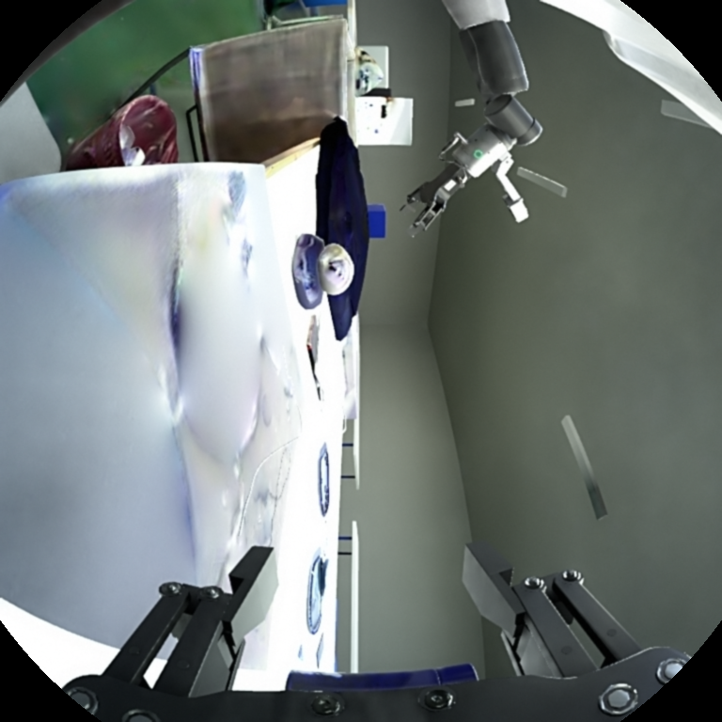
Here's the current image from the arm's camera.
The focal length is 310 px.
* **range the dark flat block at (312, 361) to the streaked blue-grey tray at (316, 602):** 0.428 metres
* **point (335, 234) depth from viewpoint:** 0.490 metres
* **distance camera to the dark blue tray at (322, 470):** 0.599 metres
* **the dark navy cloth at (346, 155) depth (from camera):** 0.507 metres
